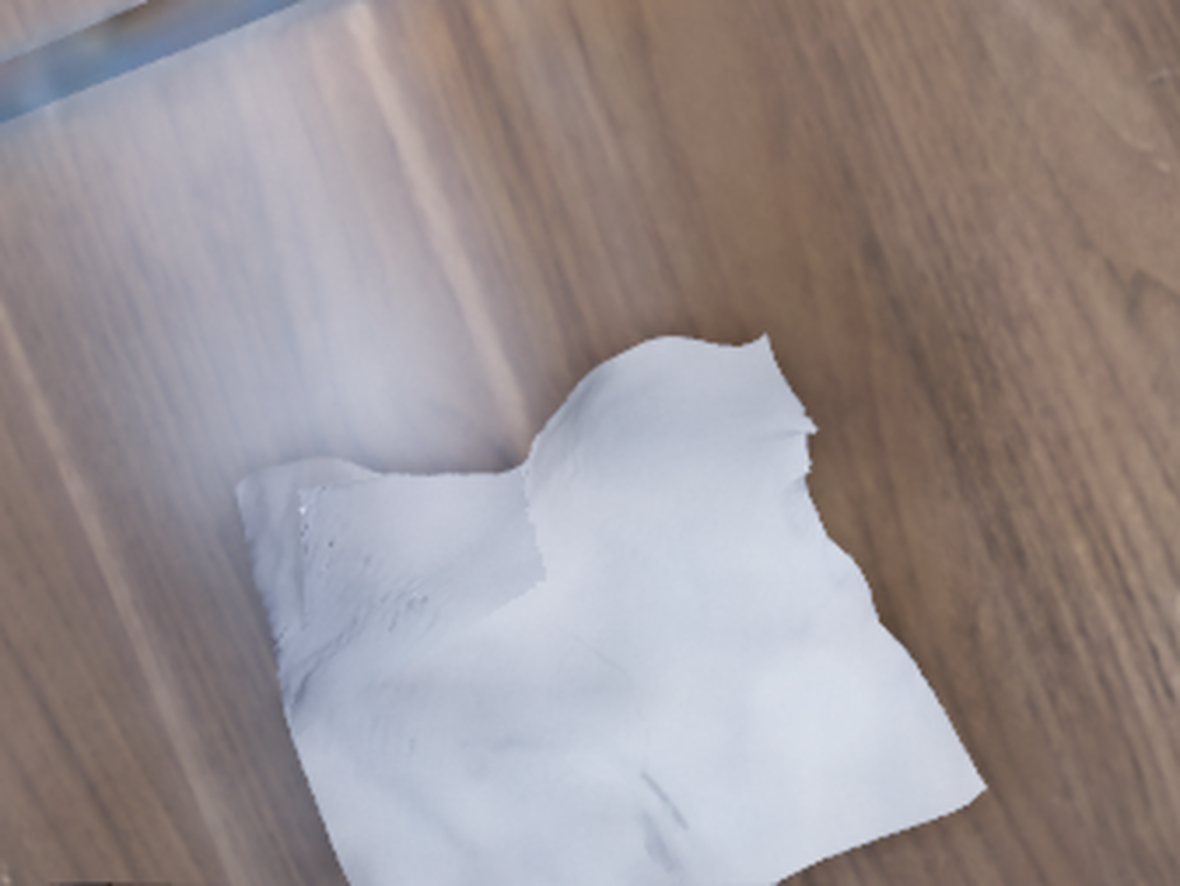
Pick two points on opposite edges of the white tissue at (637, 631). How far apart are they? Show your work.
Physical size ≈ 14.0 cm
Edge pixels: (301, 760), (845, 553)
Size in the image = √((845 − 301)² + (760 − 553)²) = 582 px
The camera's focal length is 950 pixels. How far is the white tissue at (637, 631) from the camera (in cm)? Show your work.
Depth = focal length × physical size / size in the image = 950 × 14.0 / 582 = 22.9 cm
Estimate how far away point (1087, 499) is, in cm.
23.6
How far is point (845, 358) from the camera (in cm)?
23.6
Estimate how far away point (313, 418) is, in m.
0.23
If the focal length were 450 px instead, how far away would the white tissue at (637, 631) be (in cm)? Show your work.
Depth = focal length × physical size / size in the image = 450 × 14.0 / 582 = 10.8 cm
